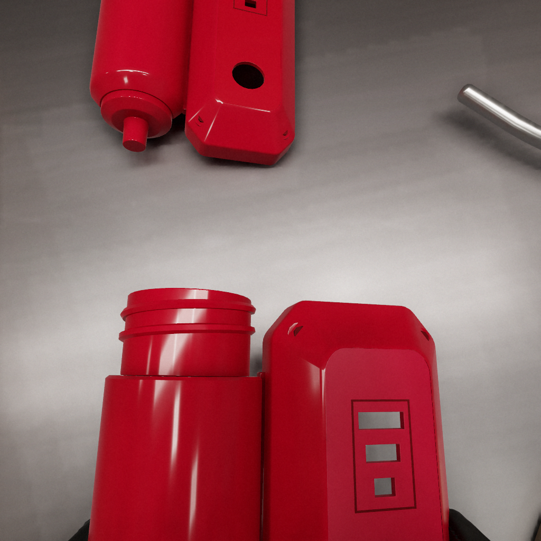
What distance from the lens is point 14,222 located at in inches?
5.99

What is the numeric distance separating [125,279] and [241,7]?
10.8 centimetres

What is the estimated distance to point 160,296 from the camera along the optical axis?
8.0 cm

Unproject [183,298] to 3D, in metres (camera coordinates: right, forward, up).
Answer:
(-0.017, 0.079, -0.006)

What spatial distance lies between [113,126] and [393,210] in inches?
4.31

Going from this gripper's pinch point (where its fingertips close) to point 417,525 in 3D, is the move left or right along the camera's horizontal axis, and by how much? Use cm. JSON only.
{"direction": "right", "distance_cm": 2.7}

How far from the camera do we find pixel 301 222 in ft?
0.504

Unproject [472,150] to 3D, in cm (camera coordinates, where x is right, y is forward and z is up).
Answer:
(8.1, 16.2, 4.8)

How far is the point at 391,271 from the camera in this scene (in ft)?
0.491

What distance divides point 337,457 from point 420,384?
0.076ft

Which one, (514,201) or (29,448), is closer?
(29,448)

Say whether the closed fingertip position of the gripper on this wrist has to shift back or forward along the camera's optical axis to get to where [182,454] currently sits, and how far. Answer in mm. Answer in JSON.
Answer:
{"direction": "back", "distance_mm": 21}

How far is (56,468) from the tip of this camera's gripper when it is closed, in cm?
8.2

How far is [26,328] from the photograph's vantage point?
0.469ft

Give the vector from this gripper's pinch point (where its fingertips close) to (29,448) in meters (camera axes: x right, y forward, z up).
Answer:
(-0.080, 0.042, 0.001)

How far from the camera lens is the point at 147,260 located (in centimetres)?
14.9

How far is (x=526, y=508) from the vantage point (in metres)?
0.131

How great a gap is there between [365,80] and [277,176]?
0.058 metres

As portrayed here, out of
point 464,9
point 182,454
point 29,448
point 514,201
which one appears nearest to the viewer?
point 182,454

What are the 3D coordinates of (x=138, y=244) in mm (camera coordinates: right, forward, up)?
(-49, 151, 10)

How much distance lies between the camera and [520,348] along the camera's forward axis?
0.470 feet

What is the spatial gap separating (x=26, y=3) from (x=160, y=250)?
0.424ft

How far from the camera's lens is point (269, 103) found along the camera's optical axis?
0.142 m

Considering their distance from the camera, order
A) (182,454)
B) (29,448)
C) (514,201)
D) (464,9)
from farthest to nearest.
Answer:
(464,9), (514,201), (29,448), (182,454)

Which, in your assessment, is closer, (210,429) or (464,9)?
(210,429)

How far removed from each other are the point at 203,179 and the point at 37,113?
7.4 cm

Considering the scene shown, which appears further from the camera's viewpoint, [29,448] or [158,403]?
[29,448]
